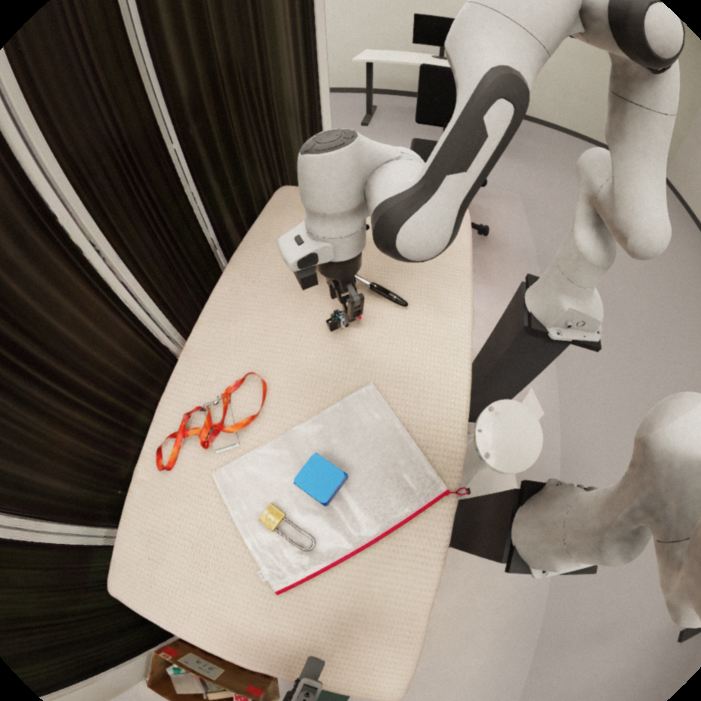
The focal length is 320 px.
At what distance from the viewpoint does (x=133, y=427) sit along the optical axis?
1.919 feet

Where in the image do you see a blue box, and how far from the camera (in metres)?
[324, 473], 0.462 metres

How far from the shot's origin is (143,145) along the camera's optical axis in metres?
0.56

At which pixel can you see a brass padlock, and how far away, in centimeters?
(267, 517), 46.6 centimeters

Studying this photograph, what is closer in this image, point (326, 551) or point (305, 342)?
point (326, 551)

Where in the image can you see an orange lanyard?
(218, 415)

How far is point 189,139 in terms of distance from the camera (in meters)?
0.71

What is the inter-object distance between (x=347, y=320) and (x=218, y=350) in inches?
11.17

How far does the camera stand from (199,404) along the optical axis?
58.8 cm

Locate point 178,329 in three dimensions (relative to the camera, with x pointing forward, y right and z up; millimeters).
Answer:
(731, -433, 53)

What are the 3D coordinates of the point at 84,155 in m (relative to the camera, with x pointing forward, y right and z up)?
(0.341, -0.453, 0.331)

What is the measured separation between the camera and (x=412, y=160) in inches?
13.56

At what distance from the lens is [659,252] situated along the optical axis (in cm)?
31.5

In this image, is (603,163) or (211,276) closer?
(603,163)

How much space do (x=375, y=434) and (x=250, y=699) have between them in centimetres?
61.8

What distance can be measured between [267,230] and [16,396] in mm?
718

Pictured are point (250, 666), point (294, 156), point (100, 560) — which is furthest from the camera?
point (294, 156)

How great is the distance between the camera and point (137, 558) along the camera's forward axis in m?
0.43

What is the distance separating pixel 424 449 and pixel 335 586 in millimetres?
283

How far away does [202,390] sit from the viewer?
0.60 meters
